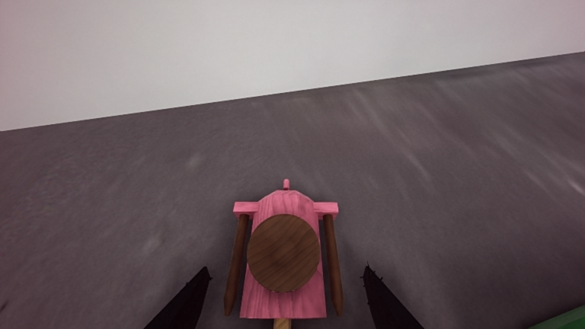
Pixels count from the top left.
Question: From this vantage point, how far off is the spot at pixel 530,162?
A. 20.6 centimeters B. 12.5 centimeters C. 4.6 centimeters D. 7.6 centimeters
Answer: A. 20.6 centimeters

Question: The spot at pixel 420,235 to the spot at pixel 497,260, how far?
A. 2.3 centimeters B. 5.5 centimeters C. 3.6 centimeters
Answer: B. 5.5 centimeters

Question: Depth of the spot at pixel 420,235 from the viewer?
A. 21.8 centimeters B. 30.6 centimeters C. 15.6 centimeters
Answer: C. 15.6 centimeters

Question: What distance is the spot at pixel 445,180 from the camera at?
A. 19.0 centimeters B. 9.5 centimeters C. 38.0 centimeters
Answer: A. 19.0 centimeters

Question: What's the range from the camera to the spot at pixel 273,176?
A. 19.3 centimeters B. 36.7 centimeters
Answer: A. 19.3 centimeters

